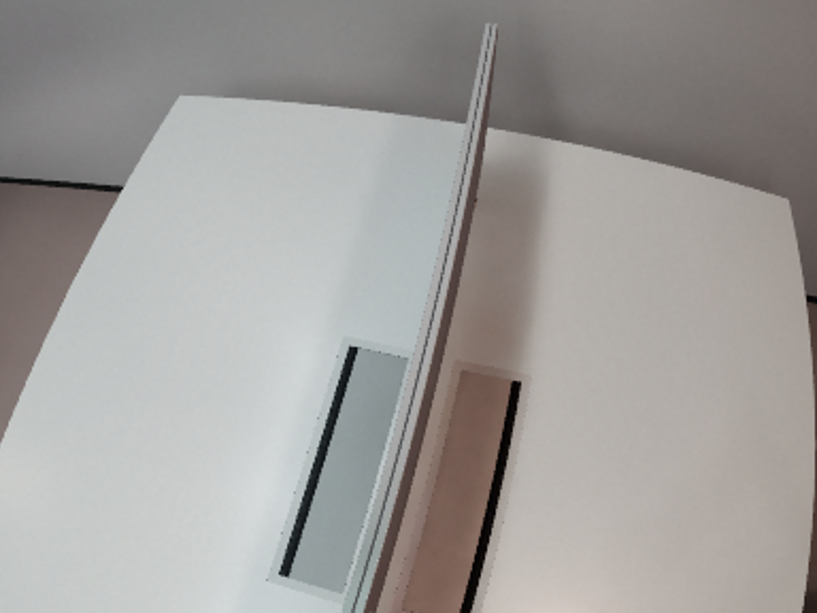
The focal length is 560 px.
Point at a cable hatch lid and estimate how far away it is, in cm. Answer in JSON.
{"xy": [358, 475], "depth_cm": 78.1}
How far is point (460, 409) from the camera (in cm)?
80.8
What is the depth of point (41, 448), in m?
0.85
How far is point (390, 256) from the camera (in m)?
0.95
